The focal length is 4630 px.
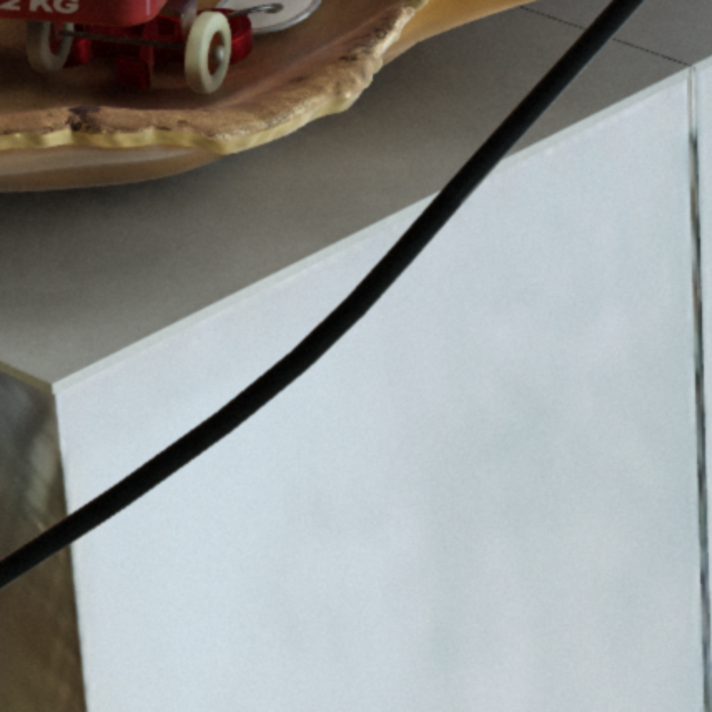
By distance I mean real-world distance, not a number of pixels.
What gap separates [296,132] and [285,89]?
0.093 m

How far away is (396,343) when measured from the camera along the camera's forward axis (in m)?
1.151

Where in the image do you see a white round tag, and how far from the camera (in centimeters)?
(288, 0), 121.9 centimeters

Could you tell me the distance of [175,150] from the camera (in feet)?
3.593

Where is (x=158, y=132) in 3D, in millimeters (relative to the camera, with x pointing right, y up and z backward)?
(-45, 51, -1063)

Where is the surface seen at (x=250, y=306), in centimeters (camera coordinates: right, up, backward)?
(-2.5, 1.2, -110.8)

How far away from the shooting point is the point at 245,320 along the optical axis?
43.62 inches

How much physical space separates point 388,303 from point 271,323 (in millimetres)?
41

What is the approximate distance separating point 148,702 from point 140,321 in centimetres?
9.8

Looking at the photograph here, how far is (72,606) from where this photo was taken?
3.598 ft

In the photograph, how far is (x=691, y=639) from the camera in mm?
1281

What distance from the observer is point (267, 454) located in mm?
1129

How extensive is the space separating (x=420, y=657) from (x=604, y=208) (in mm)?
125

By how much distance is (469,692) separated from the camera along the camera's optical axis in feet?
3.988

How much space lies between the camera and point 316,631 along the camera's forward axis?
1.163 meters
